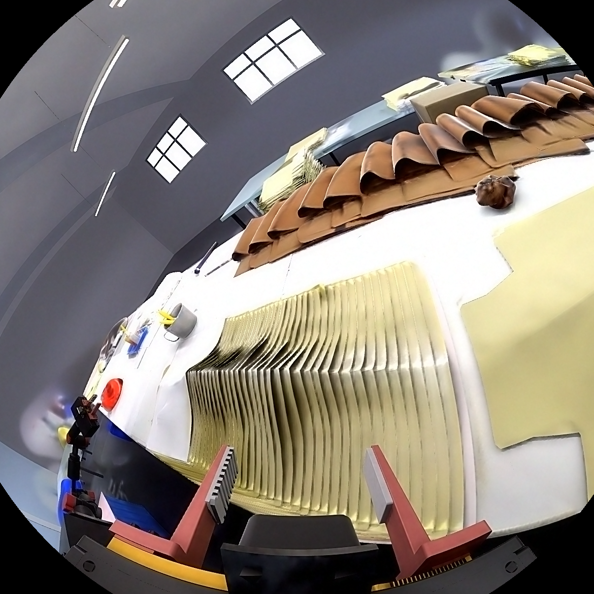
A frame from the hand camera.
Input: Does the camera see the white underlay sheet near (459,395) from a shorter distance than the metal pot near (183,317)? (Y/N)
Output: Y
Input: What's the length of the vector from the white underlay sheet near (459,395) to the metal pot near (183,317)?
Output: The direct distance between the white underlay sheet near (459,395) and the metal pot near (183,317) works out to 37.4 in.
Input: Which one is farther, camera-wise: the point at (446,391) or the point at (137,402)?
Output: Of the point at (446,391) and the point at (137,402), the one sitting further away is the point at (137,402).
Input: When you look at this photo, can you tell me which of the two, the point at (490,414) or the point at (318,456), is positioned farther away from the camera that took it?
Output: In this photo, of the point at (490,414) and the point at (318,456), the more distant one is the point at (318,456).
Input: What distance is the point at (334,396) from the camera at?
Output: The distance between the lens and the point at (334,396) is 14.6 in.
